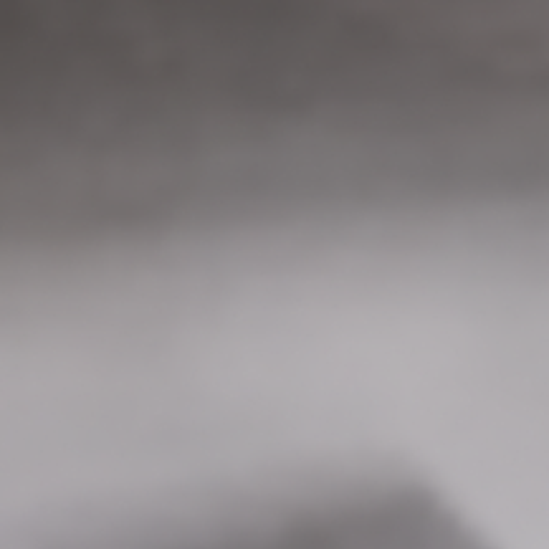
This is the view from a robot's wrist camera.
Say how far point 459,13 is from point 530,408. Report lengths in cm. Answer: 4.3 centimetres
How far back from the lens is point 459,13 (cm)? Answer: 16.0 centimetres
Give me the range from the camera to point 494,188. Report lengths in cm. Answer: 16.1 centimetres
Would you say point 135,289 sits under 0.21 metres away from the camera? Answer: yes
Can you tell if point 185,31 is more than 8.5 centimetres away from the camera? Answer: yes
